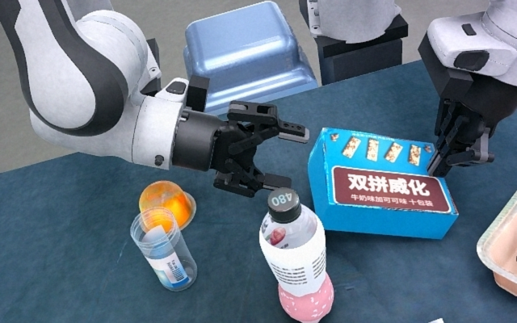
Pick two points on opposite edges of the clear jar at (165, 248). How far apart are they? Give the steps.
True span ≈ 5.1 cm
Edges: (146, 258), (184, 240)
Apparent span = √((184 - 146)² + (258 - 240)²) = 42 px
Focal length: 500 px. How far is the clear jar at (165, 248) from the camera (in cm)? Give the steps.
Distance = focal length × true span / apparent span = 500 × 5.1 / 42 = 60.7 cm
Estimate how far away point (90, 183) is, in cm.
84.9
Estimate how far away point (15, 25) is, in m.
0.46
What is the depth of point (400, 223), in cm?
62.2
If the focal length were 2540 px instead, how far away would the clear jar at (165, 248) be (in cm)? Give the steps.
Distance = focal length × true span / apparent span = 2540 × 5.1 / 42 = 308.4 cm
